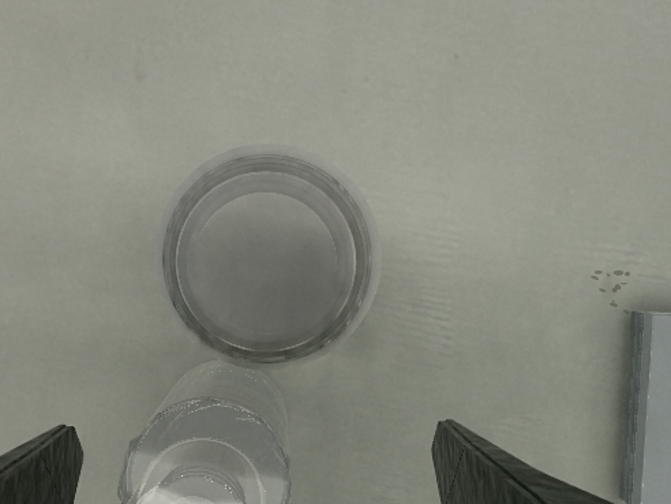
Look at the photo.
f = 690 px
nearer item, the spot at (6, 486) vs the spot at (628, 361):
The spot at (6, 486)
the spot at (41, 448) vs the spot at (287, 256) nearer camera:
The spot at (287, 256)
the spot at (322, 342) observed depth:
0.114 m
the spot at (235, 180)-the spot at (453, 444) closer to camera:
The spot at (235, 180)
estimated 3D distance, the spot at (6, 486) to the spot at (453, 444):
0.079 m
range the spot at (628, 361) to the spot at (322, 342):
0.185 m
